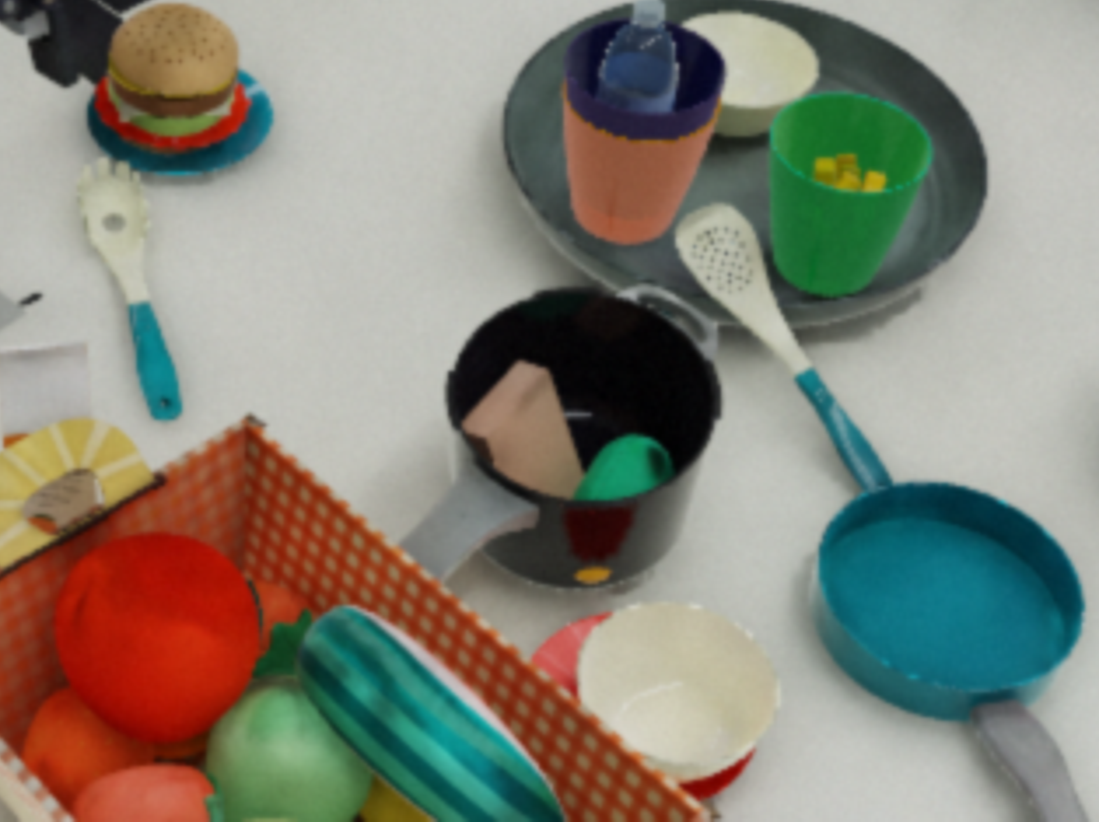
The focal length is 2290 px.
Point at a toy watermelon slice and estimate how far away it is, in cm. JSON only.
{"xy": [407, 736], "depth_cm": 84.2}
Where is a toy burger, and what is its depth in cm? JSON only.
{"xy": [166, 50], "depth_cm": 117.0}
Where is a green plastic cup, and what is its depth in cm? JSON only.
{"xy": [824, 229], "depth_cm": 109.7}
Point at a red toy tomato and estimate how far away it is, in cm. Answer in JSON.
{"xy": [155, 645], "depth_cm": 85.8}
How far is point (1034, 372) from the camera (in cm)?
111.6
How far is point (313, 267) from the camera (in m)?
1.15
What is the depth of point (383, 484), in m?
1.05
